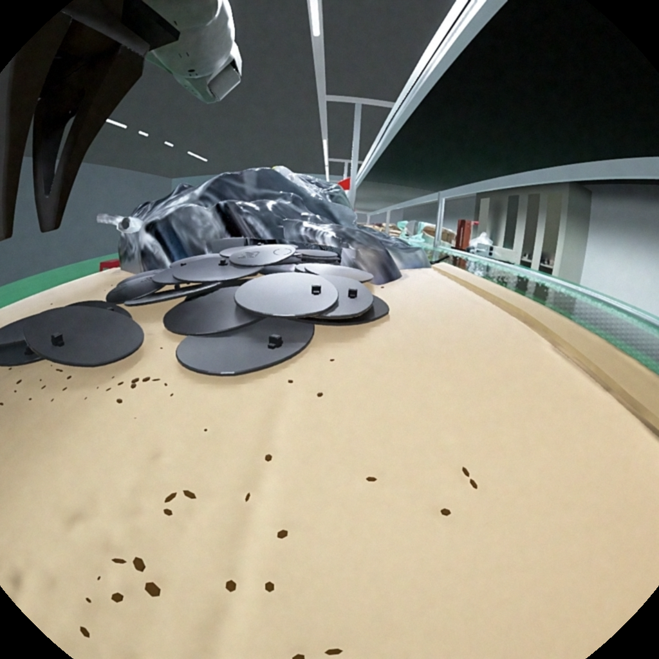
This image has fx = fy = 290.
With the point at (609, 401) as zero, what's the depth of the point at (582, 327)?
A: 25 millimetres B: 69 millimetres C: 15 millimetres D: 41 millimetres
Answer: D
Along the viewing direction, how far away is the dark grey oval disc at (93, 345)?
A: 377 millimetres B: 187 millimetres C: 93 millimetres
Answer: C
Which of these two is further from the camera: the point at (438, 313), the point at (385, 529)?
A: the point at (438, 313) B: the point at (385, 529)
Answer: A
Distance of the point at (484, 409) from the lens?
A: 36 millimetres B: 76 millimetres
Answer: B
